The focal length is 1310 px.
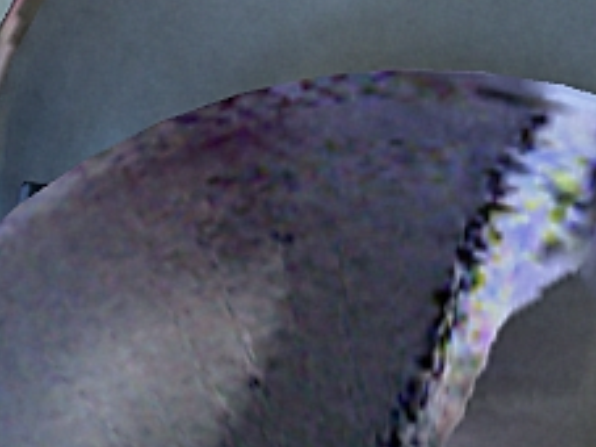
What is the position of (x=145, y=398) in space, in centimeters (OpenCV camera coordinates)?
(-1.4, 1.6, 12.1)

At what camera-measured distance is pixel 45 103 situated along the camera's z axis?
18.3 cm

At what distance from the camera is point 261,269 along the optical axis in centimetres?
12.3

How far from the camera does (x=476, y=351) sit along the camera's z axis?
4.66 inches

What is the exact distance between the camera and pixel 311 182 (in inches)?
4.94

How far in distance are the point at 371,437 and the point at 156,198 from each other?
3.1cm

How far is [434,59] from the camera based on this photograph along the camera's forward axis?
26.9cm

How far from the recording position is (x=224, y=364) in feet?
0.395

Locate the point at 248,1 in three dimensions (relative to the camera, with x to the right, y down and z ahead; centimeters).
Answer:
(-0.8, -3.6, 22.0)

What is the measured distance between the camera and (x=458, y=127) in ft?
0.415

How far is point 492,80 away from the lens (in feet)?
0.420

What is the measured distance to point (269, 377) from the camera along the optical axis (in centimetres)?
11.9

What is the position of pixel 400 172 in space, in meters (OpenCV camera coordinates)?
(0.010, -0.005, 0.125)
